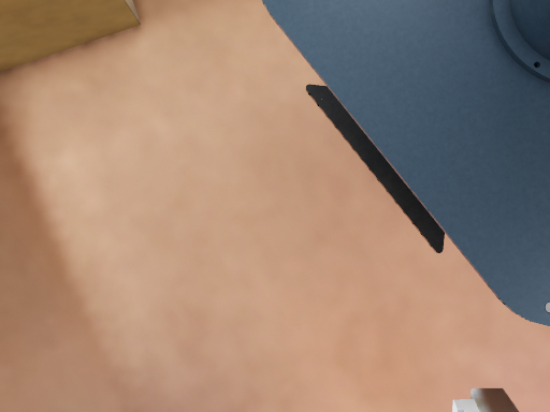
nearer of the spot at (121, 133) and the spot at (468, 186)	the spot at (468, 186)
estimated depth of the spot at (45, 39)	91.8 cm
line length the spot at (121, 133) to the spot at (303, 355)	40.7 cm
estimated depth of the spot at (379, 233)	93.7 cm
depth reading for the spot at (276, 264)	93.8 cm
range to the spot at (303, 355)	92.6 cm
